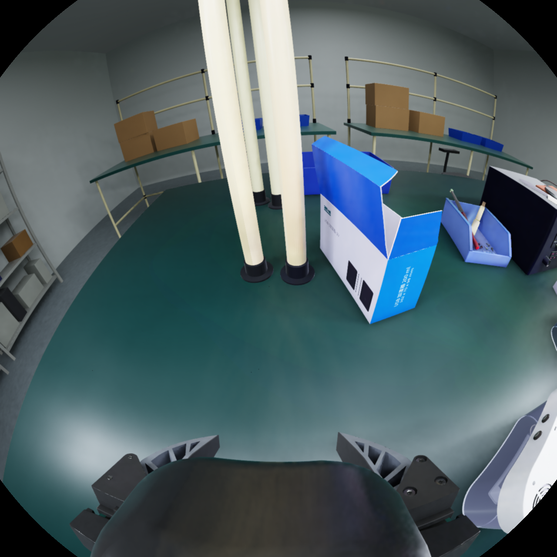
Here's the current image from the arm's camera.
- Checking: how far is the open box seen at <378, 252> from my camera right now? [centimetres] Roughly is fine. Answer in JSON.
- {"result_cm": 22}
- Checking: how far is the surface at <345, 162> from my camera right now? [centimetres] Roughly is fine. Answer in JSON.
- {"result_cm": 20}
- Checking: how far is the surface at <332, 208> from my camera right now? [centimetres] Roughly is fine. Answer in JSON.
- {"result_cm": 30}
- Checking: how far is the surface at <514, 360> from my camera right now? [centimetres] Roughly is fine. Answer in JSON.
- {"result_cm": 19}
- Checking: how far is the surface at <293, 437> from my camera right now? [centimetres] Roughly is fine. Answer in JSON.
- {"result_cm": 19}
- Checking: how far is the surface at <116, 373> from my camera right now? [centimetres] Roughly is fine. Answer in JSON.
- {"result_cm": 24}
